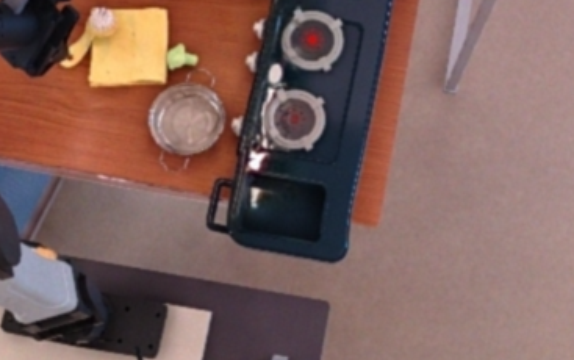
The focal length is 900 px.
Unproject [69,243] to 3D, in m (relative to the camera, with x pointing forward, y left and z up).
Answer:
(1.954, 0.450, -0.130)

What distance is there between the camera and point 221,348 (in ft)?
3.92

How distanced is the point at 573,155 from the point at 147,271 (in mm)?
1083

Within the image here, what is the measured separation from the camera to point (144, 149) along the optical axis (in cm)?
123.9

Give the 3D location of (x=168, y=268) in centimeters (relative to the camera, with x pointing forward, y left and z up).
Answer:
(193.3, 24.5, -18.2)

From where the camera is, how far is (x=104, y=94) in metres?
1.26

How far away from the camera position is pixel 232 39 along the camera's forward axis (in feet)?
4.13

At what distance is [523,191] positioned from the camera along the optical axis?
75.45 inches

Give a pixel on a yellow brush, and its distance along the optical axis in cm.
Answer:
(97, 24), 123.3 cm

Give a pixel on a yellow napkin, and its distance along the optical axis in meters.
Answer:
[139,55], 1.251 meters

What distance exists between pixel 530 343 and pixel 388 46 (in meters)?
0.89

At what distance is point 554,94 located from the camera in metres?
1.95

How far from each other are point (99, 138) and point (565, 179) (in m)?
1.09

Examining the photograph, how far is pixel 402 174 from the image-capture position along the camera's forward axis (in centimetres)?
193.8

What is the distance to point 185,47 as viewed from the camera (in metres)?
1.26

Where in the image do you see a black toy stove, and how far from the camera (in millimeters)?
(283, 176), 1174 millimeters

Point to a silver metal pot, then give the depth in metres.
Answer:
(191, 105), 1.244 metres

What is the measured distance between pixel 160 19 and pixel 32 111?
212 millimetres
